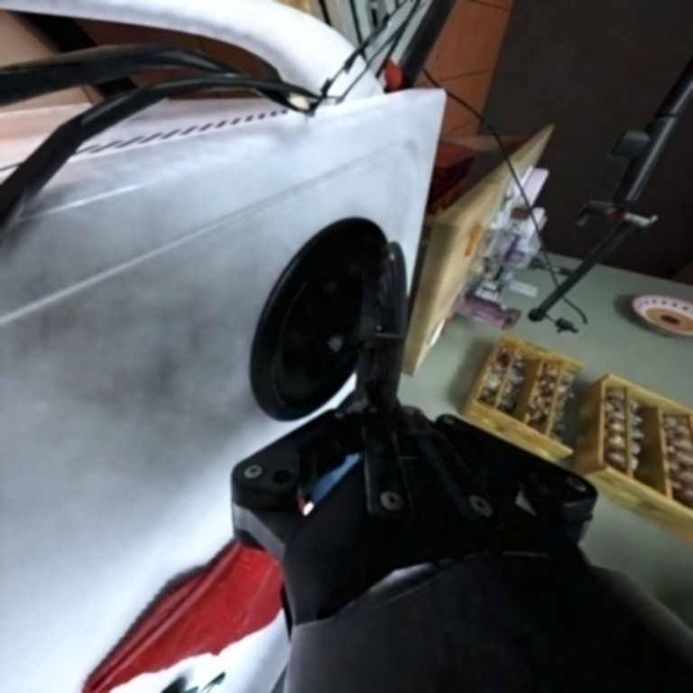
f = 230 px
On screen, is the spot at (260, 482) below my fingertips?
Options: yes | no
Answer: yes
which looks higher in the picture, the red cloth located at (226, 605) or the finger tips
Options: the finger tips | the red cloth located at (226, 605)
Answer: the finger tips
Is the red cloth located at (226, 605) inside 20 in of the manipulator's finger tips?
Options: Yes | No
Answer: Yes
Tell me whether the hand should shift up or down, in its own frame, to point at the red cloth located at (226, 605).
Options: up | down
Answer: down
